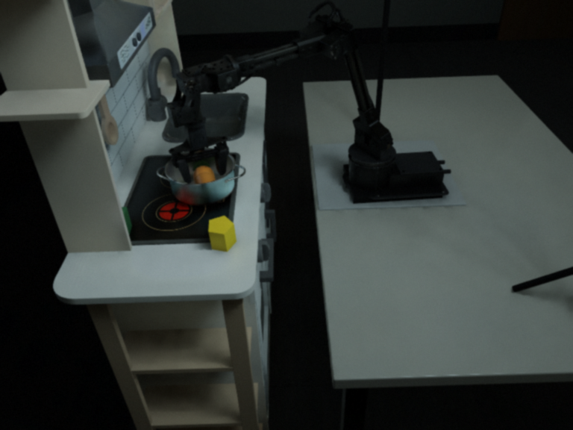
Q: Is the spot at pixel 462,137 less than 26 in from the camera?
A: no
Q: please estimate depth for the tap spout at 151,69
A: 42.0 in
Q: What's the spatial distance between the wooden spoon at 107,131 and the tap spout at 151,69?
A: 11.5 in
Q: Tell me how far into the scene the wooden spoon at 107,131 sits, measured from the camera.
A: 32.9 in
